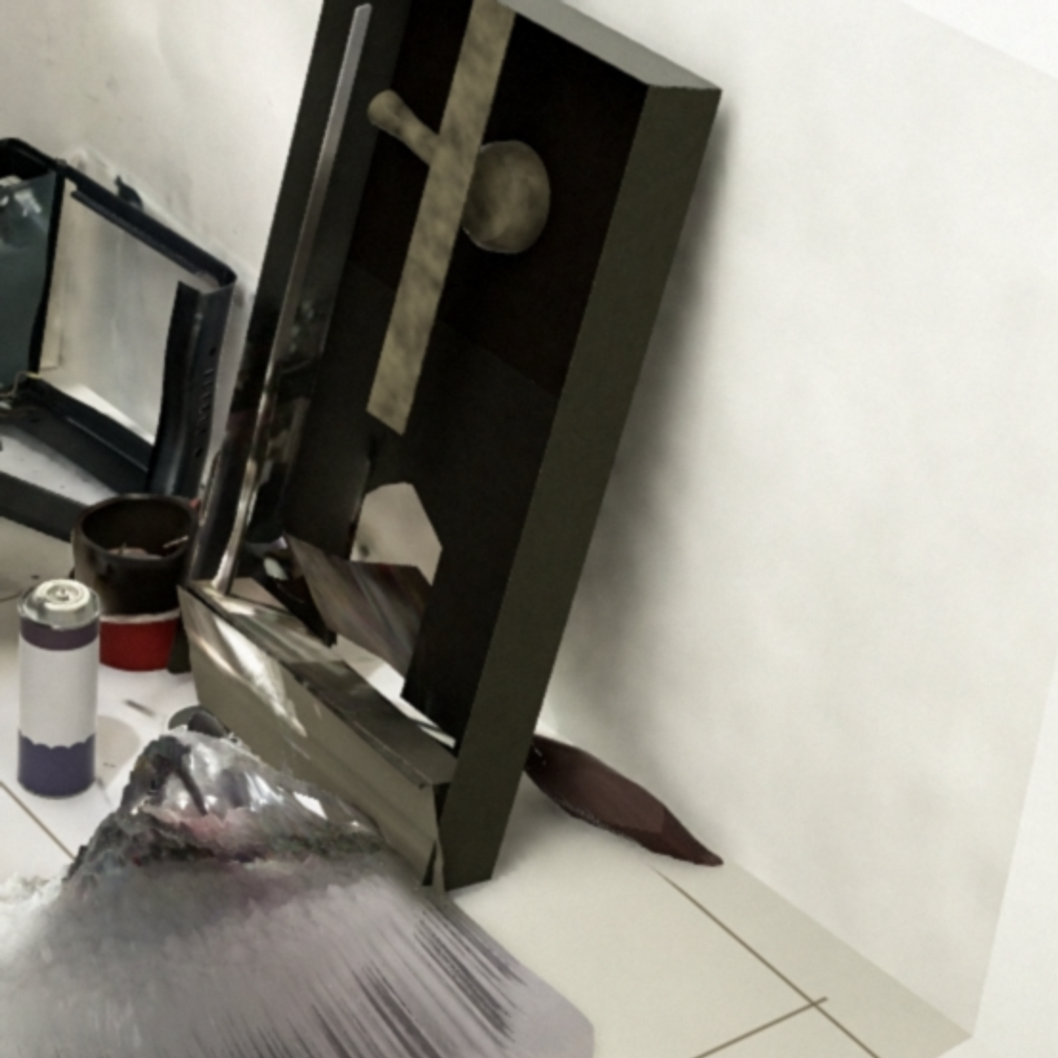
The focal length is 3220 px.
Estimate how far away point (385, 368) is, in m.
2.622
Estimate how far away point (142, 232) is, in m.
3.056
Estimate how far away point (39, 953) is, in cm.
246.6
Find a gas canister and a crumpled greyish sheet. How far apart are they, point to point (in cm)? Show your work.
Gas canister: at (73, 626), depth ≈ 261.4 cm
Crumpled greyish sheet: at (318, 798), depth ≈ 265.1 cm
Difference in the image plane ≈ 24.1 cm
Depth difference = 265.1 − 261.4 = 3.7 cm
Distance = √(difference in the image plane² + depth difference²) = √(24.1² + 3.7²) = 24.4 cm
